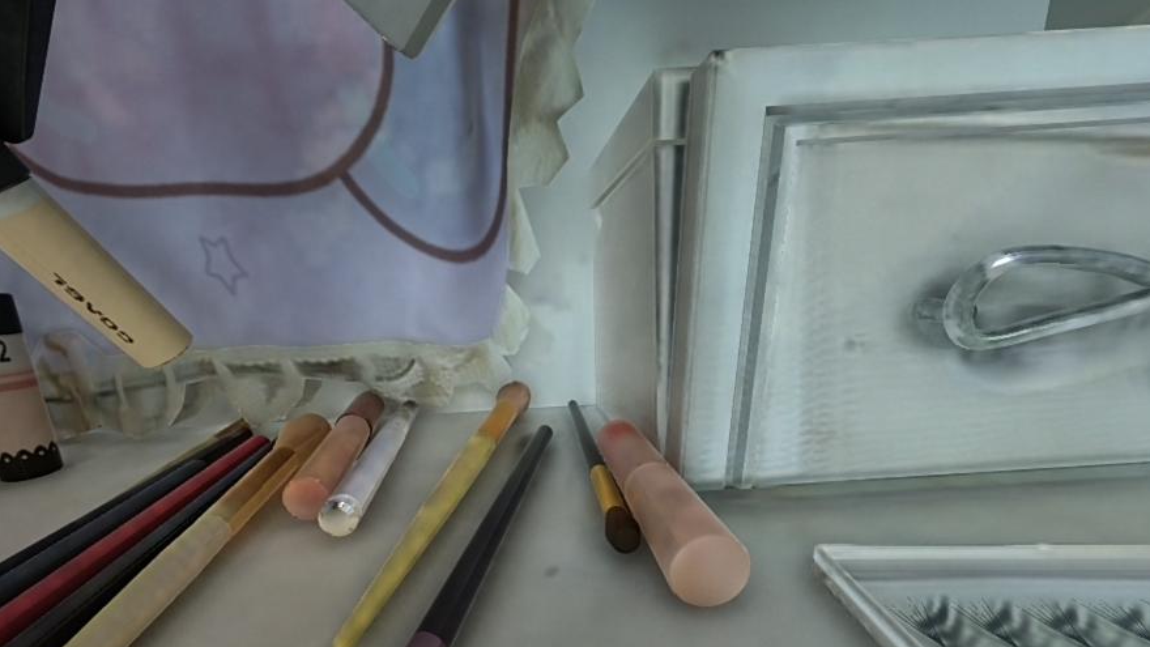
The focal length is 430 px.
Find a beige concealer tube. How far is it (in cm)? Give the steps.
Position in the image: (3, 215)
Edges: (56, 294), (99, 242)
Apparent size = √((99 − 56)² + (294 − 242)²) = 67 px
True size ≈ 1.7 cm
Distance = focal length × true size ÷ apparent size = 430 × 1.7 ÷ 67 = 10.9 cm
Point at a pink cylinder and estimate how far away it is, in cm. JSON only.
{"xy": [707, 579], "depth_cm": 8.8}
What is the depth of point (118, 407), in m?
0.22
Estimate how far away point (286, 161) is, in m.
0.19
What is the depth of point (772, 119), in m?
0.11
